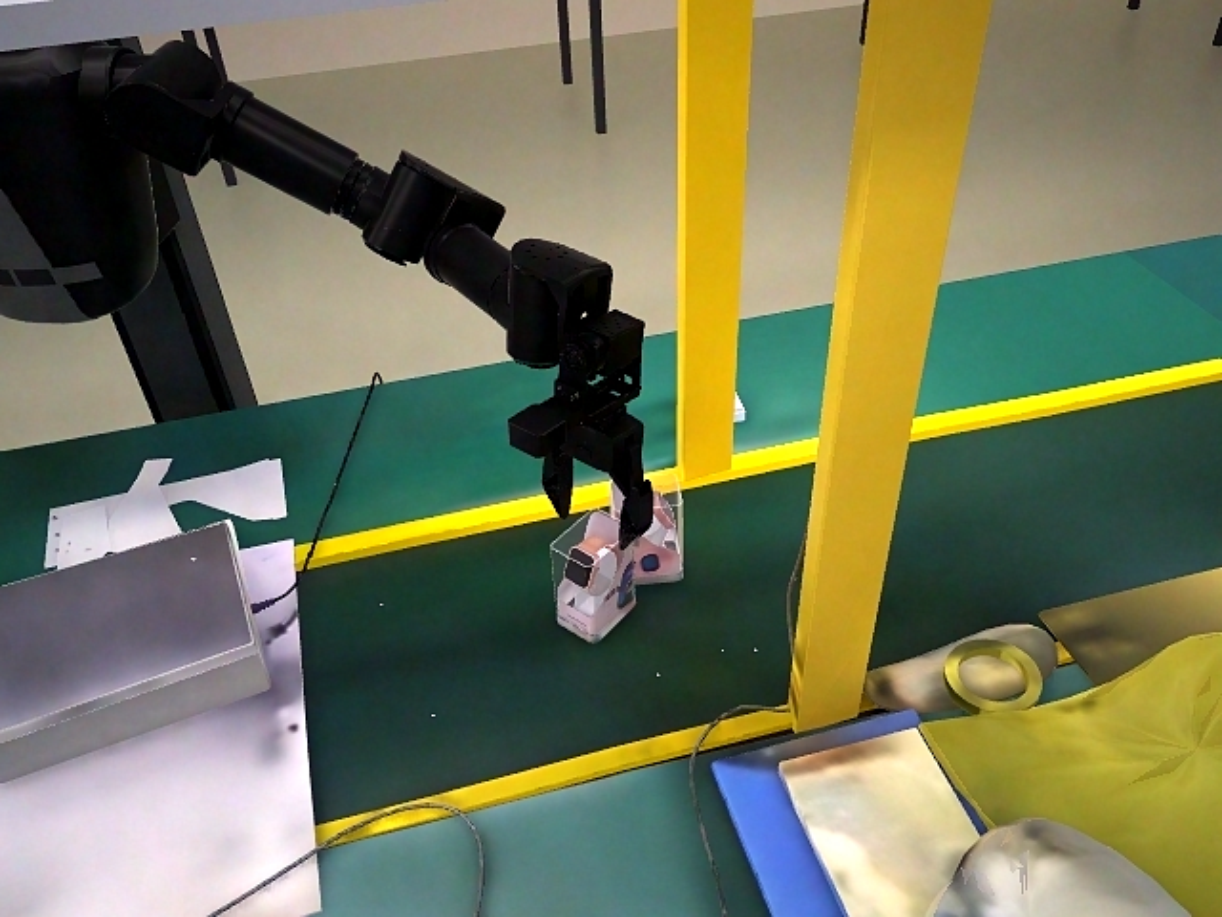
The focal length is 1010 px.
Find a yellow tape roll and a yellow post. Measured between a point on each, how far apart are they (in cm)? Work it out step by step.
Yellow tape roll: at (1022, 660), depth ≈ 115.2 cm
Yellow post: at (716, 186), depth ≈ 118.1 cm
Difference across the image ≈ 64.5 cm
Depth difference = 118.1 - 115.2 = 2.9 cm
Straight-line distance = √(difference across the image² + depth difference²) = √(64.5² + 2.9²) = 64.6 cm
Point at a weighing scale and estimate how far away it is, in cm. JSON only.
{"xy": [126, 637], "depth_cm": 112.6}
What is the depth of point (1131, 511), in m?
1.39
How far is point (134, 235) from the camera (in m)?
1.29
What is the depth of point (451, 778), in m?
1.11
